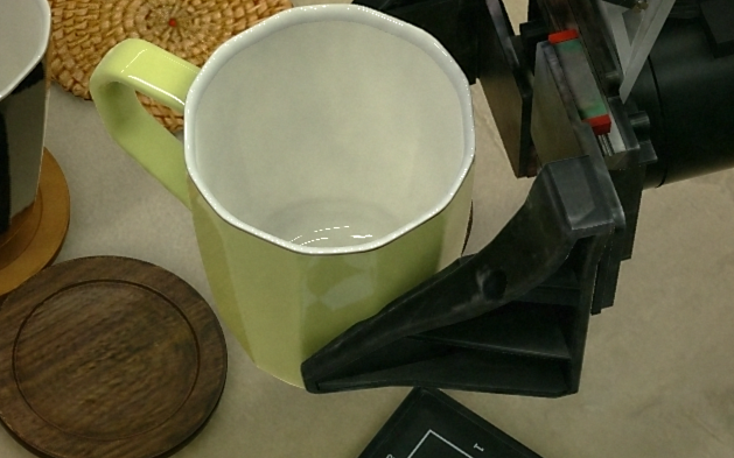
How far is the yellow-green cup at (330, 104) from me, looking through this camera? Answer in a sentence.
=> It's roughly 61.3 centimetres from the lens.
If I drew a straight line from the point at (477, 445) to the yellow-green cup at (330, 104), how long would it be? Answer in a sentence.
=> It comes to 17.0 centimetres.
Between the point at (678, 62) and the point at (477, 445), which is nearer the lens? Answer in a sentence.
=> The point at (678, 62) is closest.
Work out how far the point at (116, 229) is from the camera's viewpoint. Tell me briefly.
=> Close to 78.4 centimetres.
distance camera the point at (103, 276)
Answer in a sentence.
=> I'd estimate 76.2 centimetres.
